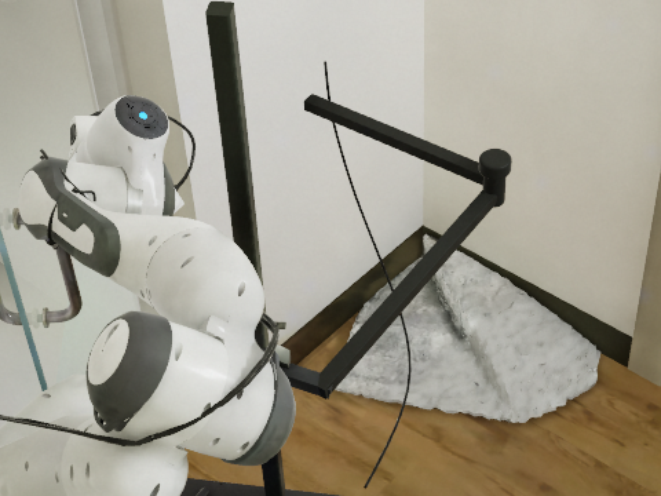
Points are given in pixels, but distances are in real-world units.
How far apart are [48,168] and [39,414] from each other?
0.937ft

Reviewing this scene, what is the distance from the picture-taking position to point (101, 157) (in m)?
1.607

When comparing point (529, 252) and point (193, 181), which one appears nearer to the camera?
point (193, 181)

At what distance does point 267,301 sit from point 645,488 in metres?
0.925

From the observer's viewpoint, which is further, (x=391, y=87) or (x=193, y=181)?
(x=391, y=87)

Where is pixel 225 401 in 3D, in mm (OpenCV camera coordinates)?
(-100, 146, 1236)

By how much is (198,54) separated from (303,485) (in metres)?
1.028

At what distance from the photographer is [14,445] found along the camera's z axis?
55.44 inches

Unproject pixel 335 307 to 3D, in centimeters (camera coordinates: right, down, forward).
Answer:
(1.2, 14.6, 316.0)

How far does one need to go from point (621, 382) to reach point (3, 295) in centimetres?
156.6

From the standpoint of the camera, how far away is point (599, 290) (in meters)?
3.006

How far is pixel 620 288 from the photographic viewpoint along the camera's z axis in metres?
2.955

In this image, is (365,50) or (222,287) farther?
(365,50)

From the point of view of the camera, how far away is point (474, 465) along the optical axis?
9.502 ft

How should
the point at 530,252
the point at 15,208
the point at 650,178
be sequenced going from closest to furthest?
1. the point at 15,208
2. the point at 650,178
3. the point at 530,252

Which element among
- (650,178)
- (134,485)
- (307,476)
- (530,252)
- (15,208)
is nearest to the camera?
(134,485)

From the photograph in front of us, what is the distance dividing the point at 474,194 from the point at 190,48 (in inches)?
39.62

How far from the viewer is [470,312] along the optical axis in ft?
10.213

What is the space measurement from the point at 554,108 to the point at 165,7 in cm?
93.7

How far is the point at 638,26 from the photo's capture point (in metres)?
2.509

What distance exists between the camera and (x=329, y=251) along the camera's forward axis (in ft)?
9.956

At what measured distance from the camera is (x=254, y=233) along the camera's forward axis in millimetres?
1556

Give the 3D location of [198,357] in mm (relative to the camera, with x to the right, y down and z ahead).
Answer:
(-125, 104, 1234)
